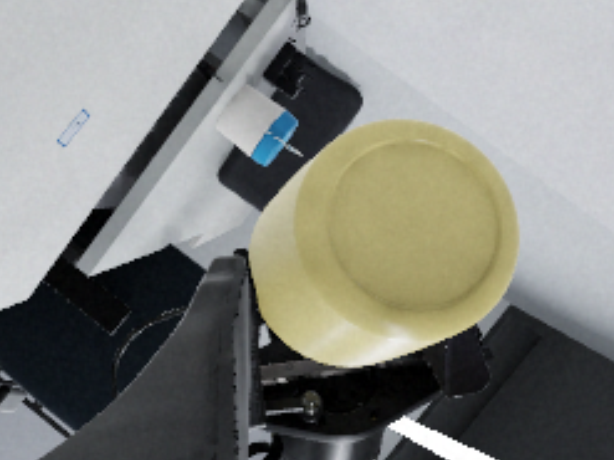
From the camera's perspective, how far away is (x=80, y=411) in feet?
4.008

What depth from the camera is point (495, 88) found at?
2.532 feet

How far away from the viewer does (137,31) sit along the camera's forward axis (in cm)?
49.0

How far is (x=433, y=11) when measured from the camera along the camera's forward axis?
0.674 m

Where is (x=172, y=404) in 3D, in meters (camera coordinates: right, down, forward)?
(-0.015, 0.019, 0.062)

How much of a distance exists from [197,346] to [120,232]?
87.8cm

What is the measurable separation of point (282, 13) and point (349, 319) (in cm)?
83.1

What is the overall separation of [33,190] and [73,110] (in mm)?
93

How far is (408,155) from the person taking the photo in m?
0.144

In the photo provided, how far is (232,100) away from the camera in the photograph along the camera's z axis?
3.145ft

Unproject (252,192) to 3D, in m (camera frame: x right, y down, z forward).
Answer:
(-0.130, -0.086, 1.272)

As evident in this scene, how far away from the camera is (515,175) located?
1.109m

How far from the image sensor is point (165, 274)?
135.1 centimetres
